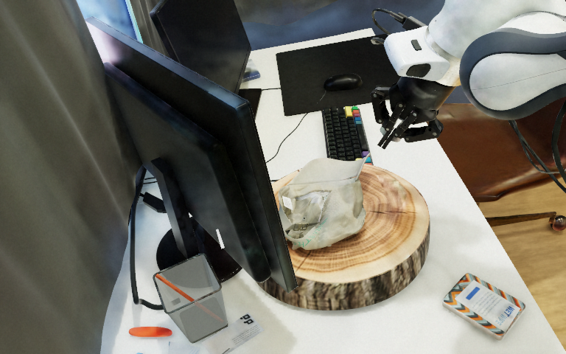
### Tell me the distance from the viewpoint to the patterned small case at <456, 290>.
30 inches.

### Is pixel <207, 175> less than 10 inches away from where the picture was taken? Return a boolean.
False

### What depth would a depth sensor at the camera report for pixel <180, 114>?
26 inches.

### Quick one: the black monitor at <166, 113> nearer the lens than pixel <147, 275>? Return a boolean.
True

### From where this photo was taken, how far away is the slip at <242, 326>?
31 inches.

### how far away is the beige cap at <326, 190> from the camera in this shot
36 inches.

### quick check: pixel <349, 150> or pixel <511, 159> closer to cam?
Pixel <349, 150>.

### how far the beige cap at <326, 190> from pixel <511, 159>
33 inches.

